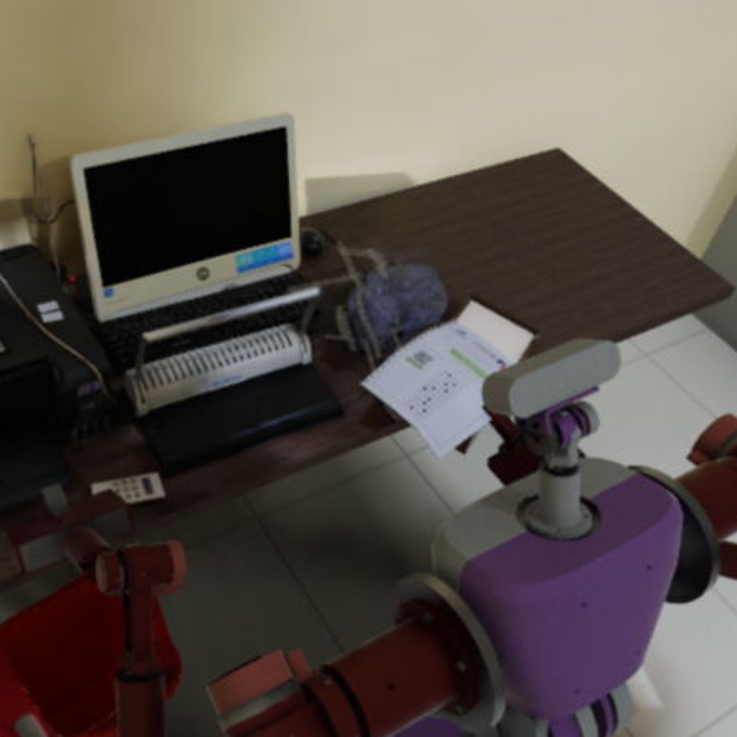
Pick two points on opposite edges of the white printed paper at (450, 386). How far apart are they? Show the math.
Real size ≈ 20.5 cm
Opposite edges: (404, 342), (487, 421)
Size in pixels = √((487 − 404)² + (421 − 342)²) = 115 px
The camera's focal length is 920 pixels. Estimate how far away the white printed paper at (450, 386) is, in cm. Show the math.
Distance from the camera = focal length × real size ÷ size in pixels = 920 × 20.5 ÷ 115 = 164.0 cm
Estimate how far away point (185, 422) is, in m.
1.621
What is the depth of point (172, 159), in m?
1.712
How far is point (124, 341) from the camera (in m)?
1.752
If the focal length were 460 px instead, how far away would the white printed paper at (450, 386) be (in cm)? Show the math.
Distance from the camera = focal length × real size ÷ size in pixels = 460 × 20.5 ÷ 115 = 82.0 cm
